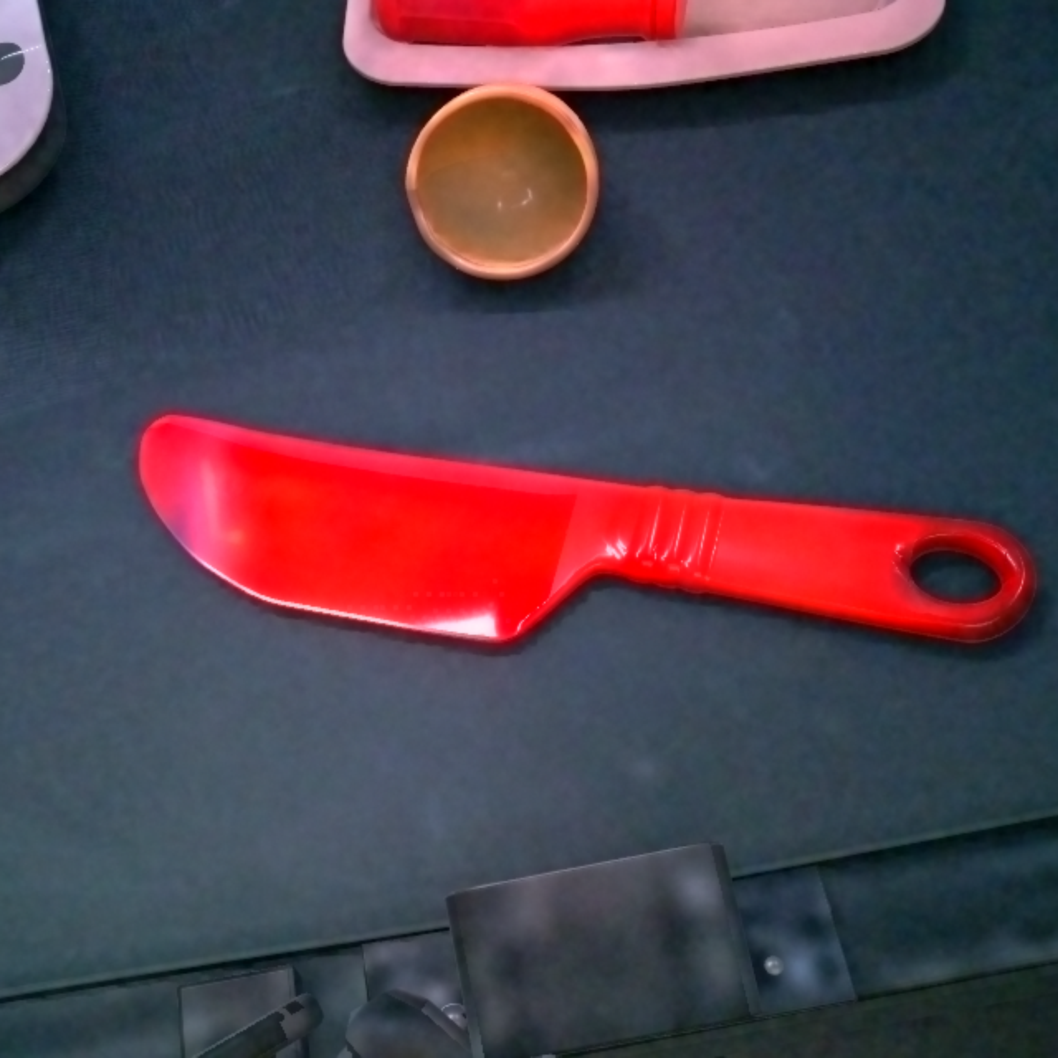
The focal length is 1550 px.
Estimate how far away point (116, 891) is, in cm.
30.5
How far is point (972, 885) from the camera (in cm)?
27.8
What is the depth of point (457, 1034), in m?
0.254
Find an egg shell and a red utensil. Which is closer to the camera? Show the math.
Egg shell: pixel (538, 167), depth ≈ 37.5 cm
Red utensil: pixel (452, 531), depth ≈ 32.9 cm
Compare the depths: 32.9 < 37.5
Answer: red utensil
